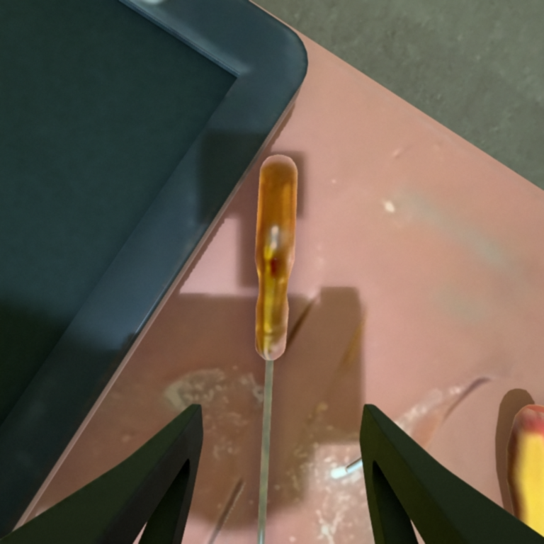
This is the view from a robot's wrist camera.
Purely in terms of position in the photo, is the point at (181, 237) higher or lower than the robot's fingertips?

higher

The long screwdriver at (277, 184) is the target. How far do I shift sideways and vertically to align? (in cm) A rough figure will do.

left: 0 centimeters and up: 6 centimeters

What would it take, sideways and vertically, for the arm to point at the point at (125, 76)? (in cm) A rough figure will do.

left: 6 centimeters and up: 10 centimeters

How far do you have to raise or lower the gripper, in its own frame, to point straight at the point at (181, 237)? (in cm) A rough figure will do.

up: 5 centimeters

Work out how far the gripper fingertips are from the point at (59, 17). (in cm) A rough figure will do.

approx. 17 centimeters

